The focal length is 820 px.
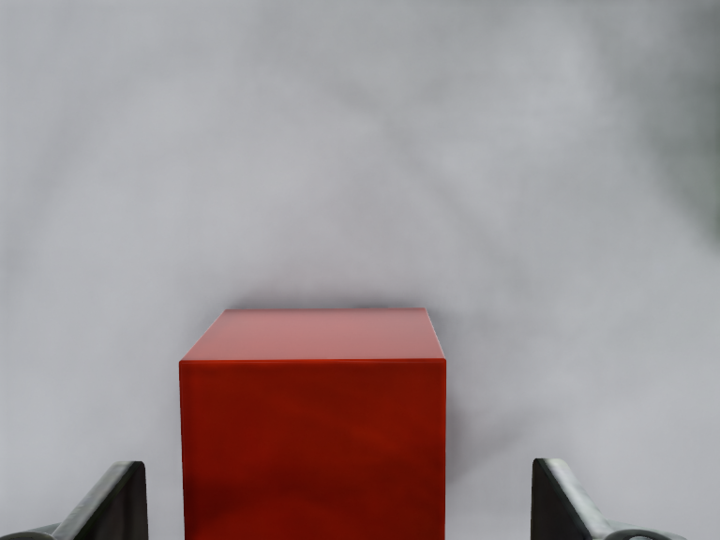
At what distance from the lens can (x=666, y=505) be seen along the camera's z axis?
21.2cm

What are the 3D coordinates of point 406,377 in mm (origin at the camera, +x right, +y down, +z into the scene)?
(9, 20, 155)

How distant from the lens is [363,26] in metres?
0.196

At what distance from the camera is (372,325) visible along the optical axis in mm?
184

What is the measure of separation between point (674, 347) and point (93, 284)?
0.146 metres

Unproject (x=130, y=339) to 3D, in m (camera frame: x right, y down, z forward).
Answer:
(-0.058, 0.018, 0.207)

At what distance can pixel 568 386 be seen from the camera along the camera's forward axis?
20.8 centimetres

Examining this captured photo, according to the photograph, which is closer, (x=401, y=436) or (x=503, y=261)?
(x=401, y=436)

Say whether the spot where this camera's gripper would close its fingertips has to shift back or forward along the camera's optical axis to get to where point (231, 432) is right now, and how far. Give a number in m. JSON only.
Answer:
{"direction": "back", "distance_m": 0.019}

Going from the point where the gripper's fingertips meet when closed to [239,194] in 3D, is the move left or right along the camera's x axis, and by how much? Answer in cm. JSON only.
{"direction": "left", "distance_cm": 2.5}

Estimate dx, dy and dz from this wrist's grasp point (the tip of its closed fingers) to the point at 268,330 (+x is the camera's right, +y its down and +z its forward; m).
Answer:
(-0.016, -0.032, 0.005)

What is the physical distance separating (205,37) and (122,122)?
0.029 m

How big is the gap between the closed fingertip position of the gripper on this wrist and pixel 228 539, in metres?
0.027

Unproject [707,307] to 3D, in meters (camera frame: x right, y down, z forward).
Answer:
(0.086, 0.009, 0.205)

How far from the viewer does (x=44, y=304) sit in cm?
20.6

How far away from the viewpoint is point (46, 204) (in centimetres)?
20.3

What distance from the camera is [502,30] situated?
0.643ft

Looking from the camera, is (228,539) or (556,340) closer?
(228,539)

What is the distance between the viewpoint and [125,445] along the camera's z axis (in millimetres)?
211

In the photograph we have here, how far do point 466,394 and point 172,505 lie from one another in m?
0.081

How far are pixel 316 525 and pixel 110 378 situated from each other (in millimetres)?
77

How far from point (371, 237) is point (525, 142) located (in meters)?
0.044

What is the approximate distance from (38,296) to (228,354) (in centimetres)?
7.3

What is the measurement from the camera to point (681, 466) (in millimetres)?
211
